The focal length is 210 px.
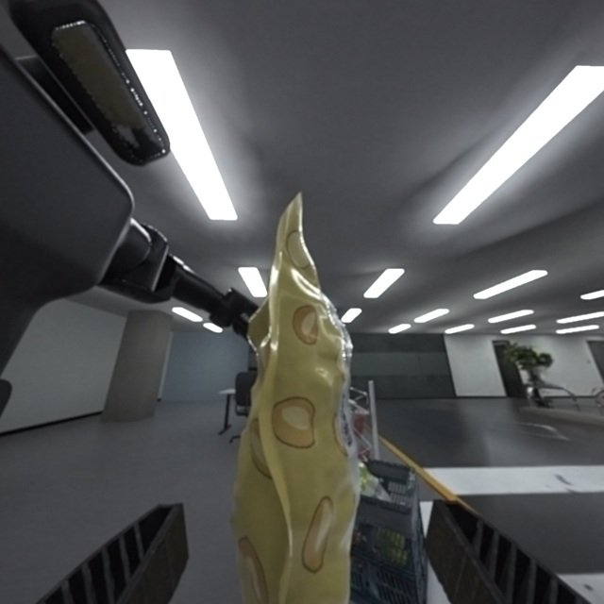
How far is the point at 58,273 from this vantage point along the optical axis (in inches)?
9.42

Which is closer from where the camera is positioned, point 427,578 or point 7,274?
point 7,274

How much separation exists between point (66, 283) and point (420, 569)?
2.486ft

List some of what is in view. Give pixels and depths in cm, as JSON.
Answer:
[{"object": "dark teal crate", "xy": [384, 516], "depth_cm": 38.6}, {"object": "yellow silver snack bag", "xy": [284, 505], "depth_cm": 5.6}]

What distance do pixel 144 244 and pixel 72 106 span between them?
19.0cm

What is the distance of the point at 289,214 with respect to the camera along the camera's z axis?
0.287ft

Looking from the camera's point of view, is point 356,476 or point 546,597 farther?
point 356,476

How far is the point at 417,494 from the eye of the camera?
1.561 feet

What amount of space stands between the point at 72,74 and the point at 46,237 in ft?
0.533

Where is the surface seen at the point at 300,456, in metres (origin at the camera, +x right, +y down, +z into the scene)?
(-0.001, 0.054, 0.073)

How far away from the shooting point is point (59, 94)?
224mm

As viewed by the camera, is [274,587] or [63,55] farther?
[63,55]

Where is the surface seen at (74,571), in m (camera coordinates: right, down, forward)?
(-0.063, 0.074, 0.057)

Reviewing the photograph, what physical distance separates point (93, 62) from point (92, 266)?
0.212 meters

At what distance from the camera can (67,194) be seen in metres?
0.234

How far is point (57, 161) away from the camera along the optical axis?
0.723 ft

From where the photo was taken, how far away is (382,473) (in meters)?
0.557

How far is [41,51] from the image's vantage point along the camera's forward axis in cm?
19.0
